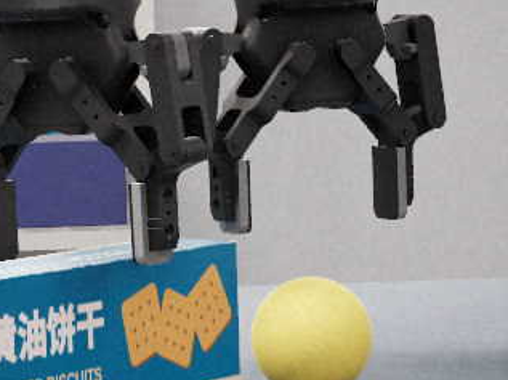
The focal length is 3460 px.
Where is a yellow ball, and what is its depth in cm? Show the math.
Position in the image: (303, 335)
Opposite edges: (251, 337), (371, 337)
Span in pixels = 371 − 251 = 120 px
Real span ≈ 6.1 cm
Distance = focal length × real span ÷ span in pixels = 3460 × 6.1 ÷ 120 = 175.9 cm
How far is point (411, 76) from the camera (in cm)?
178.4
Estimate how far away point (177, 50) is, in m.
1.542
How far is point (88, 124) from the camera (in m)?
1.562
